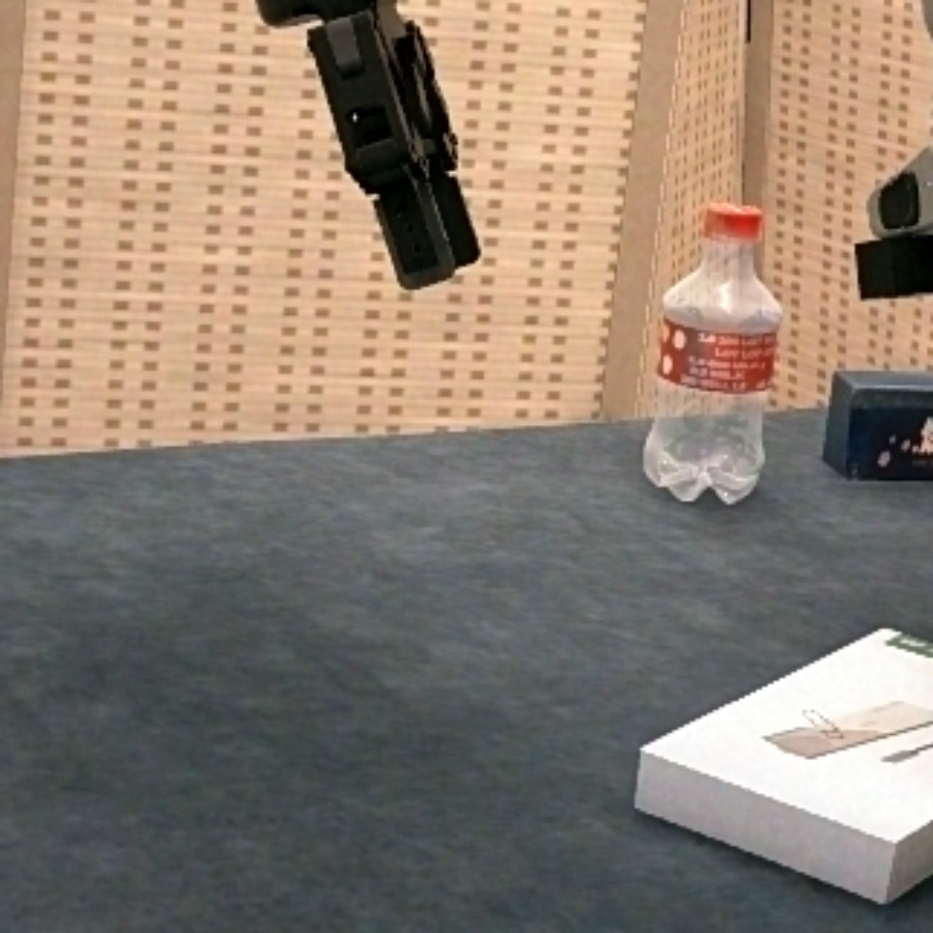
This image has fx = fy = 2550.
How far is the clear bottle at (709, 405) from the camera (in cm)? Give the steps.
True size: about 13.1 cm
Edges: (699, 495), (729, 243)
Size in the image = sqrt((729 - 699)^2 + (495 - 243)^2) = 254 px
Distance from the camera = focal length * true size / size in the image = 2550 * 13.1 / 254 = 131.5 cm
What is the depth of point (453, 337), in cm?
194.7
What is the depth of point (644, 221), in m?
1.97
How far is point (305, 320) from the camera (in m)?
1.91
